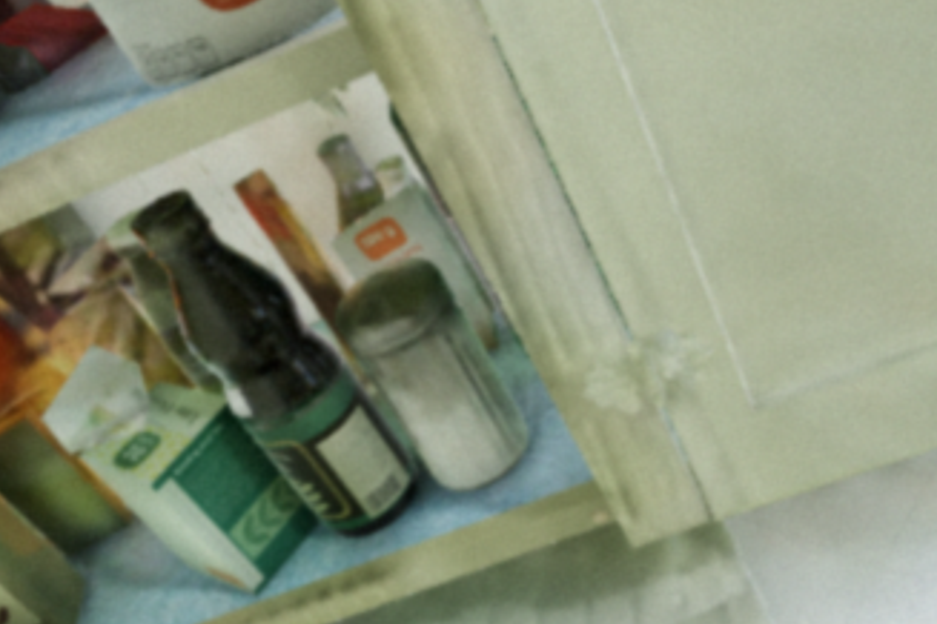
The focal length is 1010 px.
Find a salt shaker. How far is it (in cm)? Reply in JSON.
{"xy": [385, 316], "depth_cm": 55.2}
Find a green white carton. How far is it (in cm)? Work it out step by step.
Position in the image: (193, 510)
Edge pixels: (80, 362), (286, 558)
Span in pixels = √((286 - 80)² + (558 - 362)²) = 284 px
True span ≈ 17.4 cm
Distance from the camera = focal length × true span / span in pixels = 1010 × 17.4 / 284 = 61.9 cm
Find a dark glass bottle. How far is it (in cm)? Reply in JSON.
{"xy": [233, 293], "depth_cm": 52.9}
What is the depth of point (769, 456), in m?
0.535
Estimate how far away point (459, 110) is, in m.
0.408
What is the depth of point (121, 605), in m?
0.670
